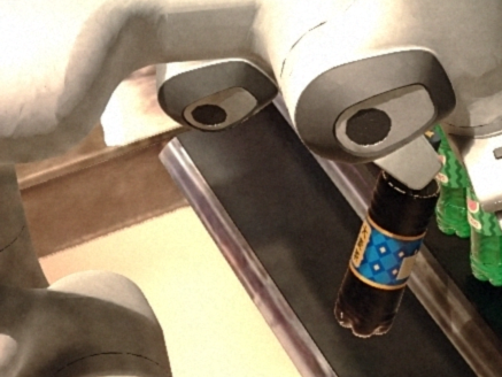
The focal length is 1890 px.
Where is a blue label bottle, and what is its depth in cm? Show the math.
Pixel: (369, 272)
Edges: (357, 240), (415, 260)
Apparent span = √((415 − 357)² + (260 − 240)²) = 61 px
Physical span ≈ 6.1 cm
Depth = focal length × physical span ÷ apparent span = 1890 × 6.1 ÷ 61 = 189.0 cm
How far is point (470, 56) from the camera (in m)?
1.291
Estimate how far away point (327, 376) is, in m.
2.702
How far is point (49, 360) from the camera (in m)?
1.443
